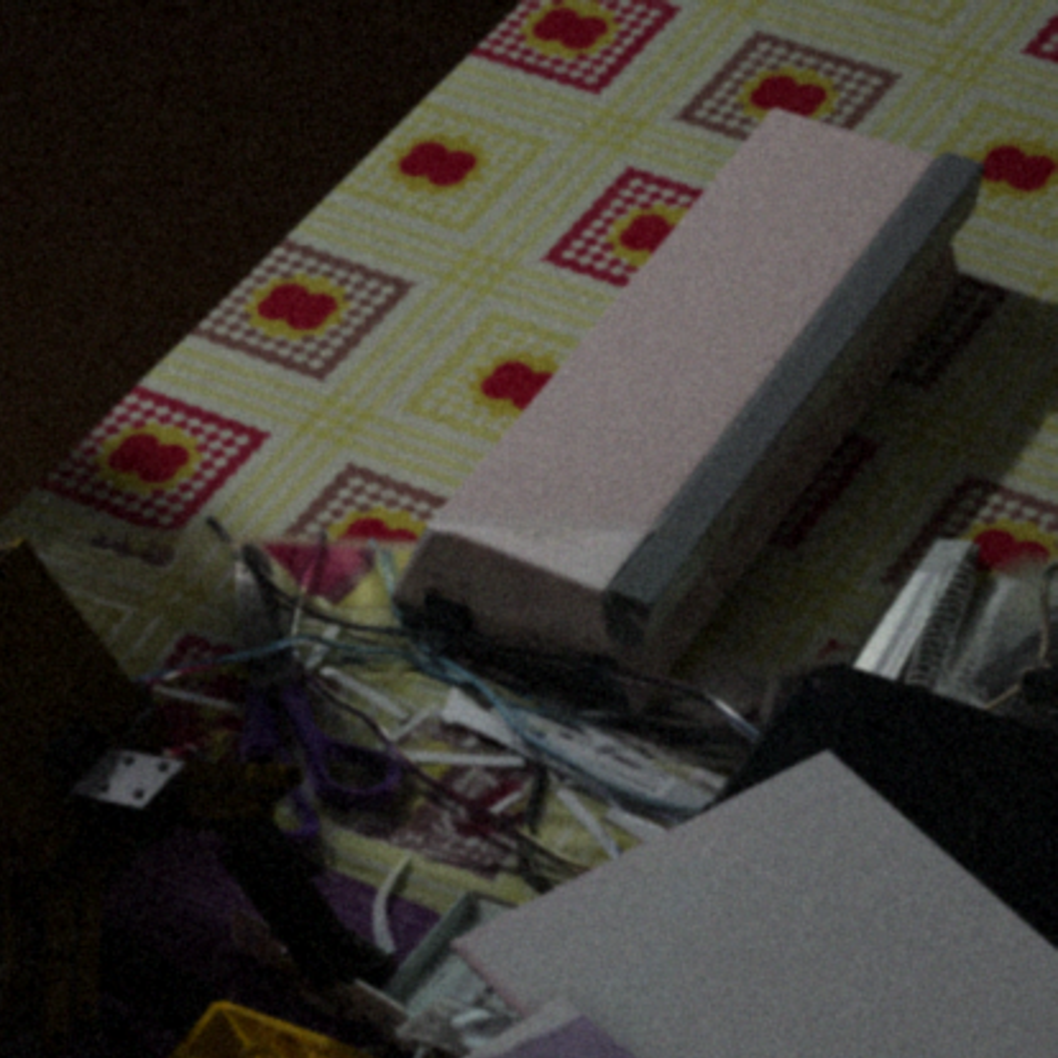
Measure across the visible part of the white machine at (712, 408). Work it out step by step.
Real size ≈ 12.0 cm
Edges: (597, 322), (809, 481)
Size in the image = √((809 − 597)² + (481 − 322)²) = 265 px
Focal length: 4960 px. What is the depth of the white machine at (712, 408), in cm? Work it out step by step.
Distance from the camera = focal length × real size ÷ size in the image = 4960 × 12.0 ÷ 265 = 224.6 cm
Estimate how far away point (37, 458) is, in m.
3.47
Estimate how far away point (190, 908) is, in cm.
208.6
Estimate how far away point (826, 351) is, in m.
2.20
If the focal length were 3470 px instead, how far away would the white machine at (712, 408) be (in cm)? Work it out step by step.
Distance from the camera = focal length × real size ÷ size in the image = 3470 × 12.0 ÷ 265 = 157.1 cm
